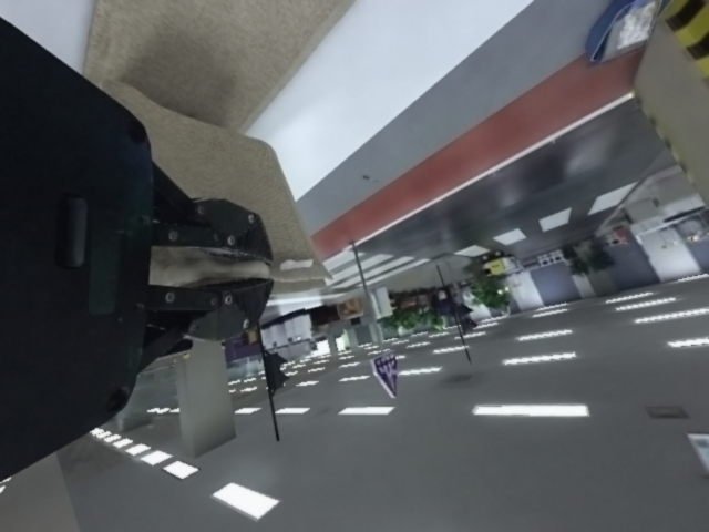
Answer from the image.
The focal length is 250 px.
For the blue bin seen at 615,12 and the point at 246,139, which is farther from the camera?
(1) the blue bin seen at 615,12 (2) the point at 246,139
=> 1
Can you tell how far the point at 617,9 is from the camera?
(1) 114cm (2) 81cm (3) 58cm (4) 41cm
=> 1
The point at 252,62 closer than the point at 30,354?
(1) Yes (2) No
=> 2
